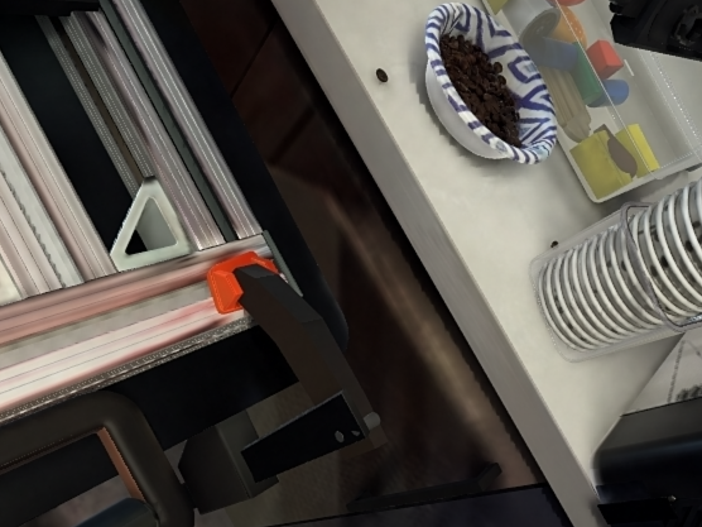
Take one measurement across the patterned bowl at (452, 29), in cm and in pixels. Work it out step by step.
Physical size ≈ 14.3 cm
Opposite edges: (443, 4), (522, 162)
Apparent size = √((522 − 443)² + (162 − 4)²) = 177 px
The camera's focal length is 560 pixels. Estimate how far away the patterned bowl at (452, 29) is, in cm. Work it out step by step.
Depth = focal length × physical size ÷ apparent size = 560 × 14.3 ÷ 177 = 45.2 cm
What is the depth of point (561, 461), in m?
0.45
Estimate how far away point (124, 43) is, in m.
0.29
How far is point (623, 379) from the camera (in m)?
0.51
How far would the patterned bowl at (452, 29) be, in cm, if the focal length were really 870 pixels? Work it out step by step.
Depth = focal length × physical size ÷ apparent size = 870 × 14.3 ÷ 177 = 70.3 cm
